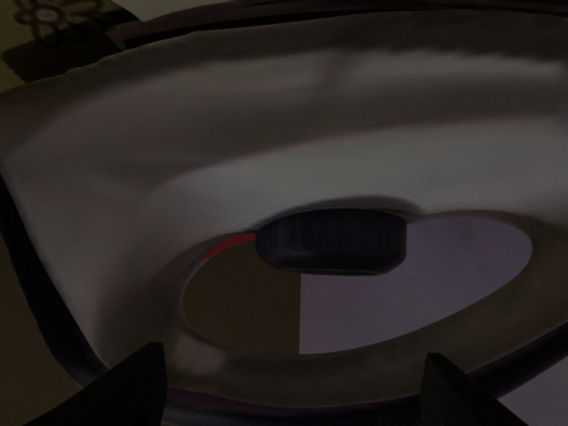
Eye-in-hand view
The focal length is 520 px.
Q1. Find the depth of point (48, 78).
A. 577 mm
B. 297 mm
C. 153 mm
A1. C. 153 mm

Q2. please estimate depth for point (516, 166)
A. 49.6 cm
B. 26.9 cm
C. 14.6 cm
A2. C. 14.6 cm

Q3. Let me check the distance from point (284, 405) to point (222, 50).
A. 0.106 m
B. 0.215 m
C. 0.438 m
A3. A. 0.106 m

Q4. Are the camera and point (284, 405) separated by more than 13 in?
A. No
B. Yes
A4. A. No

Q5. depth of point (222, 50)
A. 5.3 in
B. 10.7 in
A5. A. 5.3 in

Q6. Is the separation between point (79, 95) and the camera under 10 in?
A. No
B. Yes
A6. B. Yes

